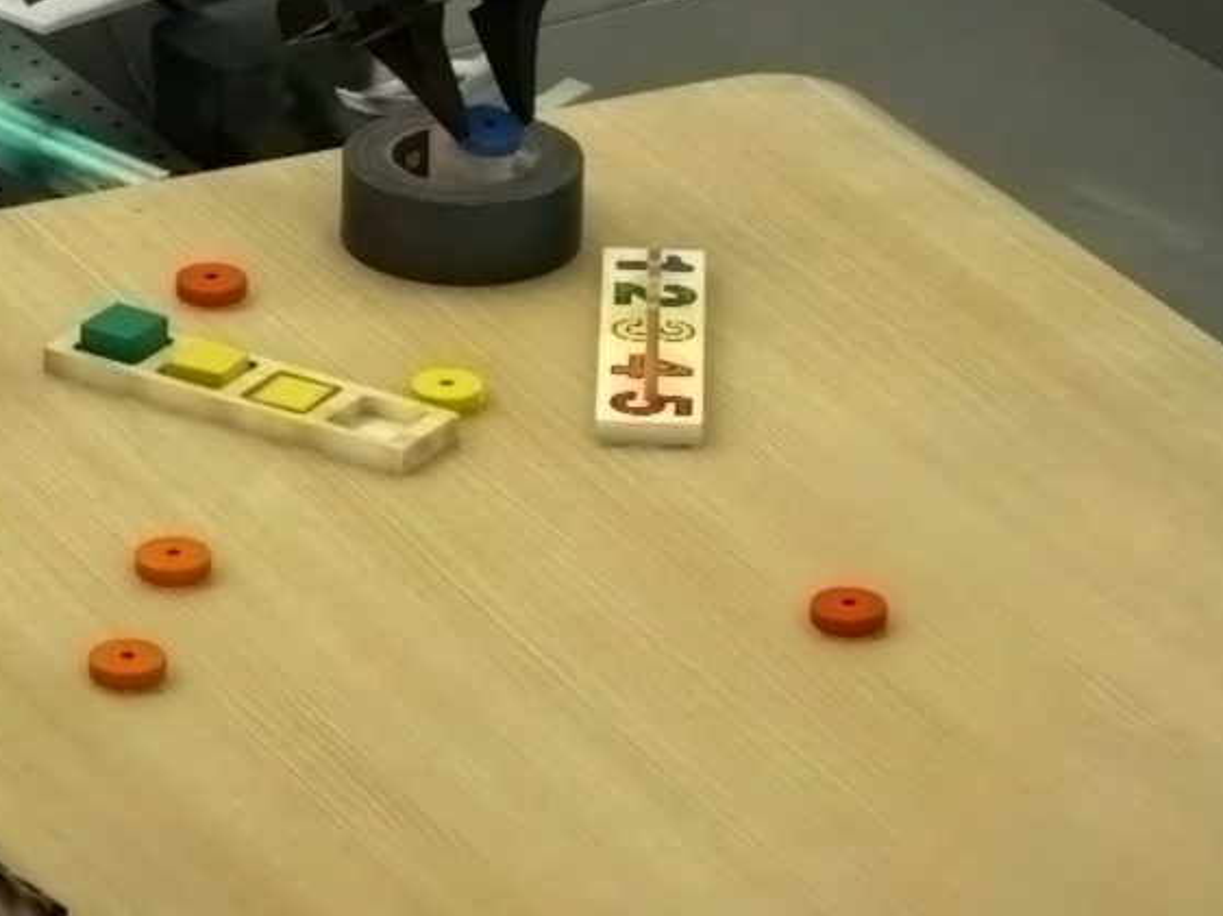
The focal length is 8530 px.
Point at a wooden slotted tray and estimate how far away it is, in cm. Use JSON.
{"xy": [360, 434], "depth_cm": 421.8}
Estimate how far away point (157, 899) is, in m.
3.792
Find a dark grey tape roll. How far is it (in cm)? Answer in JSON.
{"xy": [499, 212], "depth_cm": 440.8}
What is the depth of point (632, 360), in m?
4.312
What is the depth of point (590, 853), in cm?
384.4
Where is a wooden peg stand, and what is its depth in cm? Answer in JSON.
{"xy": [658, 307], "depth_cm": 424.5}
